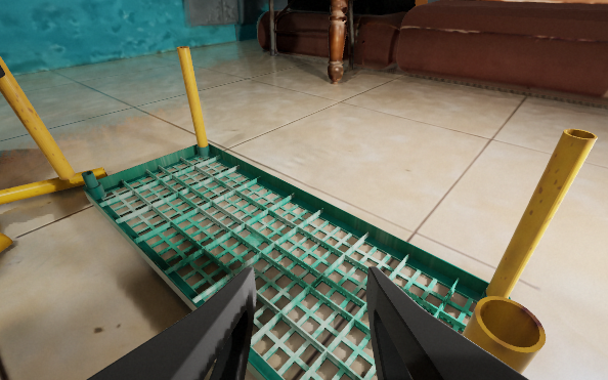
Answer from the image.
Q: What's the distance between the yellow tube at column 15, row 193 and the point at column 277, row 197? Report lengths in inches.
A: 16.1
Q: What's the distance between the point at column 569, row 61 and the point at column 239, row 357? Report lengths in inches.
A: 45.8
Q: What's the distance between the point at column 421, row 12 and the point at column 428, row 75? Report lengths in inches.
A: 8.2
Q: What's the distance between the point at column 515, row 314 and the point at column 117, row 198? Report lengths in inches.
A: 21.0
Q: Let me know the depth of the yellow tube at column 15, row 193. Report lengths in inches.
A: 19.4
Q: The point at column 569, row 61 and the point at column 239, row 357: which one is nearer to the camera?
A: point at column 239, row 357
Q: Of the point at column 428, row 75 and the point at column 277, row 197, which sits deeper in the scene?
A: point at column 428, row 75
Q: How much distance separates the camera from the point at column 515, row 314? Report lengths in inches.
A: 4.0
